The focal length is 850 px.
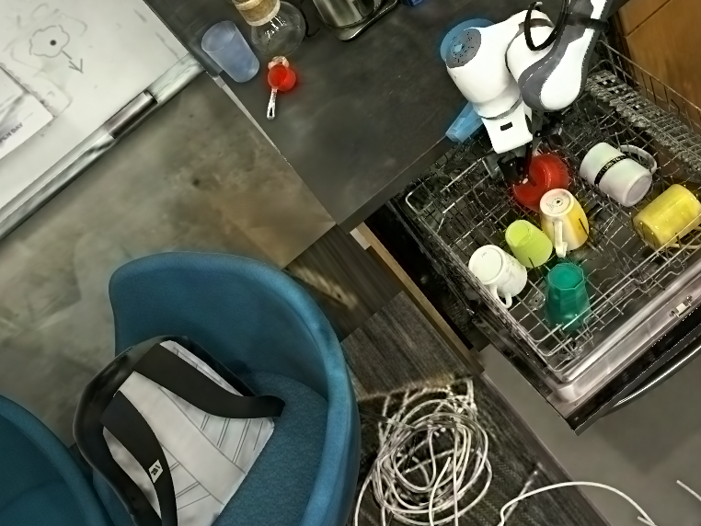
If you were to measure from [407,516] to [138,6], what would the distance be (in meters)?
1.415

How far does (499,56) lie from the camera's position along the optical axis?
1304mm

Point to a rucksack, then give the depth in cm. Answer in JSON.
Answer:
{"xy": [188, 401], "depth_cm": 180.4}

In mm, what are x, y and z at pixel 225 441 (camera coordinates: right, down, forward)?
(-276, 397, 1917)

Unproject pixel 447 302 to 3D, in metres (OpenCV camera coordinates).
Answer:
(0.240, 0.096, 2.097)

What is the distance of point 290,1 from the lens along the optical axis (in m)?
1.974

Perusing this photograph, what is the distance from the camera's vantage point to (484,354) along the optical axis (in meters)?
2.318

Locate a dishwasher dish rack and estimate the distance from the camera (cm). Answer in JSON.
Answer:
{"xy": [598, 229], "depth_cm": 168.6}

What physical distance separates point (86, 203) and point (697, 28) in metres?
1.556

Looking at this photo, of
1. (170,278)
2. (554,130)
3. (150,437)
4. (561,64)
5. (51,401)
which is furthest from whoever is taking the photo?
(51,401)

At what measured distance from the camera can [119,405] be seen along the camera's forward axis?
1.723 metres

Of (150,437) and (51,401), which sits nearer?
(150,437)

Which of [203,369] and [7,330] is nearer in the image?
[203,369]

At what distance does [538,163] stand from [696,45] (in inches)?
21.19

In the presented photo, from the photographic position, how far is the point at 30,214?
2.111 meters

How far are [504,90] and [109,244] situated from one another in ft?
4.579

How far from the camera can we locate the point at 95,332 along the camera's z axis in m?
2.554

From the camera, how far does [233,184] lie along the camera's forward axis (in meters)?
2.452

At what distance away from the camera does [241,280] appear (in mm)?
1774
